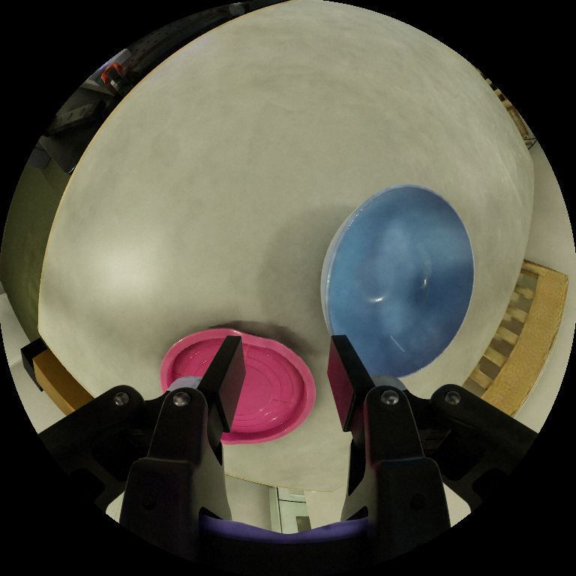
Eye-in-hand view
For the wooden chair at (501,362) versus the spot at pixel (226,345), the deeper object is the wooden chair at (501,362).
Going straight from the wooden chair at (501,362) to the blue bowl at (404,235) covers 42.4 centimeters.
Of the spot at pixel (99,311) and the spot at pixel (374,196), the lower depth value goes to the spot at pixel (374,196).
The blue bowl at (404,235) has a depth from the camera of 17.0 centimeters.
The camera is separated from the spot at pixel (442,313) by 15.6 centimeters.
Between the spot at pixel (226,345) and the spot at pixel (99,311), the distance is 22.7 centimeters.
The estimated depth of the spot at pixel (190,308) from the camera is 18.0 centimeters.
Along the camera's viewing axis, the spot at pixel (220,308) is 18.3 centimeters out.
